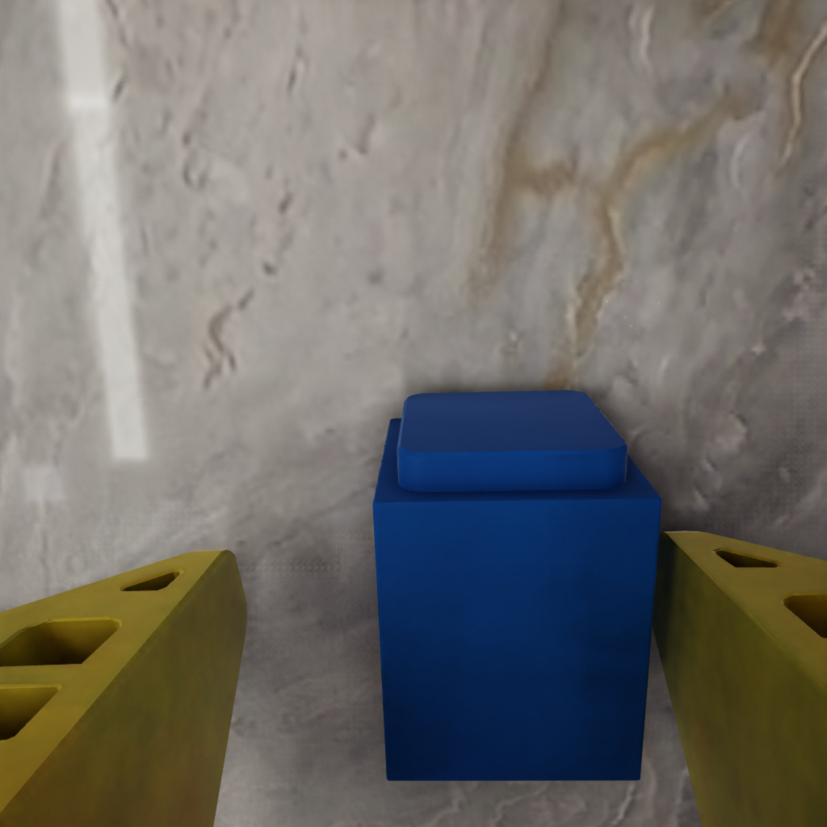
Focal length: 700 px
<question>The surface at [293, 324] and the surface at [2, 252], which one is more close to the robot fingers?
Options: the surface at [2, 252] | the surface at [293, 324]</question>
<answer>the surface at [293, 324]</answer>
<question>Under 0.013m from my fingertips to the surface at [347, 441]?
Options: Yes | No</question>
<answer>No</answer>
